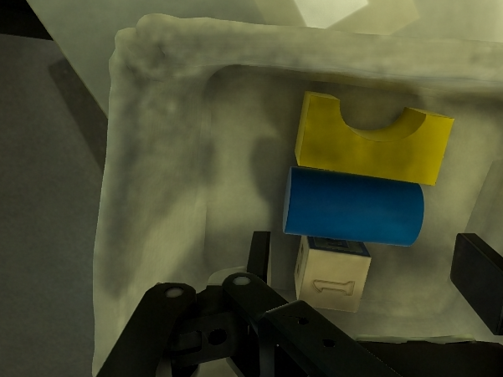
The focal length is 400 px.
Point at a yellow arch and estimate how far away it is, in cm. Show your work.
Position in the image: (418, 143)
Edges: (298, 127), (444, 151)
Size in the image = sqrt((444 - 298)^2 + (151 - 127)^2) = 148 px
True size: about 6.2 cm
Distance = focal length * true size / size in the image = 400 * 6.2 / 148 = 16.8 cm
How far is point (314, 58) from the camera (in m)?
0.108
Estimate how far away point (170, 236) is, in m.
0.174
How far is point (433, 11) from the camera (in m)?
0.187
